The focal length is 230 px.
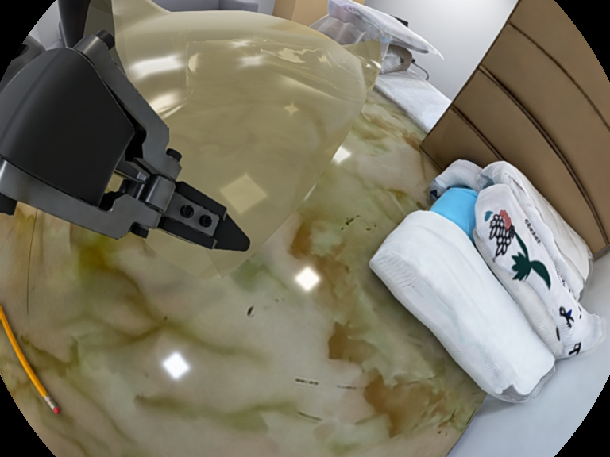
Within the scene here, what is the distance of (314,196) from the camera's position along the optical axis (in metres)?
0.234

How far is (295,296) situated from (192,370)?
102 millimetres

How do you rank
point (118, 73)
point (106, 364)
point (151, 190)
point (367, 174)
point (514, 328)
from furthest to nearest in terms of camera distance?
point (367, 174)
point (514, 328)
point (106, 364)
point (151, 190)
point (118, 73)

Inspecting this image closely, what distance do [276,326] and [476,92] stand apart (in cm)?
36.6

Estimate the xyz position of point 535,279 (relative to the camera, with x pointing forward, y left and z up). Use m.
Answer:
(0.136, -0.214, -0.047)

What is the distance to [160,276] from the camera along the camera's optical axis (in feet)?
0.527

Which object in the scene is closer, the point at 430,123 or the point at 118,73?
the point at 118,73

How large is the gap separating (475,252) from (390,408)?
0.515ft

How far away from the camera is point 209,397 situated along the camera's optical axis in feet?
0.419

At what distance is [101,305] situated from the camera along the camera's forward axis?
13.3 cm

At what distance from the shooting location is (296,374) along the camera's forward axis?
15.2 cm

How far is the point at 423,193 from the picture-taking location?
0.283 m

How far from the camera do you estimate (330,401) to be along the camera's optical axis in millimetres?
146

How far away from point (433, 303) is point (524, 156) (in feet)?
0.818

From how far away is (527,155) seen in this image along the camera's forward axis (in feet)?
0.644

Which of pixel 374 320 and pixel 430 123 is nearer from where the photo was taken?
pixel 374 320

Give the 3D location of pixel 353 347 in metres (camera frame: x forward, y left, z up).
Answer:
(0.171, -0.040, -0.098)
